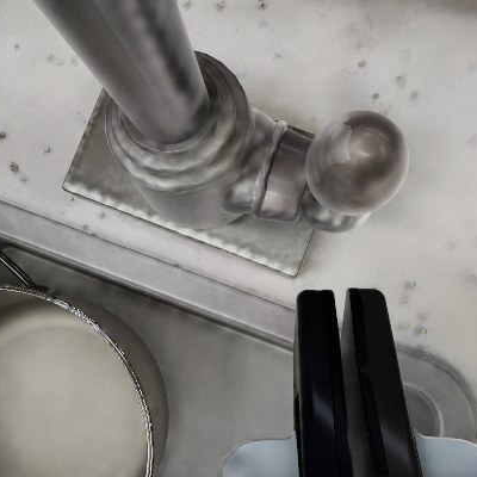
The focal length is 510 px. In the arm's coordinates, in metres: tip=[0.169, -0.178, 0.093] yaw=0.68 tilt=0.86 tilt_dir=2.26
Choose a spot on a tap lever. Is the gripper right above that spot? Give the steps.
Tap lever: pixel (328, 199)
Going straight down, the gripper lands at: (308, 301)
Gap right in the image ≈ -0.001 m
Gap up in the image ≈ 0.024 m
Image right, in the arm's axes = (cos(yaw), sin(yaw)) = (cos(0.68), sin(0.68)) = (0.778, 0.629)
Image up, in the arm's axes = (-sin(yaw), cos(yaw)) = (-0.629, 0.778)
Move = gap right · image right + gap up · image up = -0.001 · (0.778, 0.629) + 0.024 · (-0.629, 0.778) = (-0.016, 0.018) m
Target = tip + move = (0.169, -0.178) + (-0.016, 0.018) = (0.153, -0.160) m
Length of the move = √((-0.016)² + 0.018²) = 0.024 m
Lined up (within 0.02 m)? 0.024 ≥ 0.02, so no
